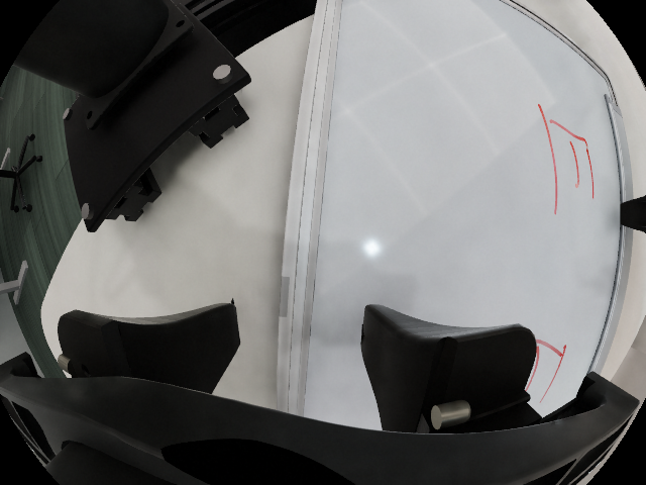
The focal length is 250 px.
Estimate the camera's range to the point at 391,303. Use inches. Reply in plain English.
It's roughly 5.1 inches from the lens.

Estimate the camera's range to the point at 229,367. Use inches. Reply in plain English.
It's roughly 5.6 inches from the lens.

Estimate the camera's range to the point at 119,224. Use inches. Reply in plain English.
It's roughly 5.3 inches from the lens.

Estimate the camera's range to the point at 177,301. Use inches. Reply in plain English.
It's roughly 5.5 inches from the lens.

Estimate the camera's range to the point at 225,262. Use inches. Reply in plain English.
It's roughly 5.4 inches from the lens.

Estimate the camera's range to the point at 432,28. Use inches. Reply in plain English.
It's roughly 4.5 inches from the lens.

Estimate how far from the lens the point at 75,225 is. Use inches. Reply in plain English.
Depth: 34.5 inches.

